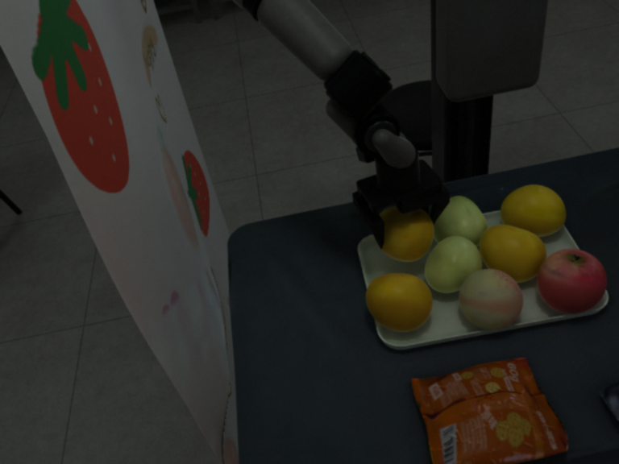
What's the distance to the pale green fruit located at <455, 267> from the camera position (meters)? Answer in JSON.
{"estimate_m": 0.83}
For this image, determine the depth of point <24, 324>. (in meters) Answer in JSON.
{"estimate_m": 2.00}
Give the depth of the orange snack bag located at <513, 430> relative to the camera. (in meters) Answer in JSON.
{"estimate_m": 0.68}
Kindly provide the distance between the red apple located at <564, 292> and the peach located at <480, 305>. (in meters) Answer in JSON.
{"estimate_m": 0.11}
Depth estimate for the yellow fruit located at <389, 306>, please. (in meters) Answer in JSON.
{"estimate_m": 0.80}
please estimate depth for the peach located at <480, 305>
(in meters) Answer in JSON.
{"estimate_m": 0.79}
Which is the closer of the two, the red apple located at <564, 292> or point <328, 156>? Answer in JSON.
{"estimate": "red apple located at <564, 292>"}
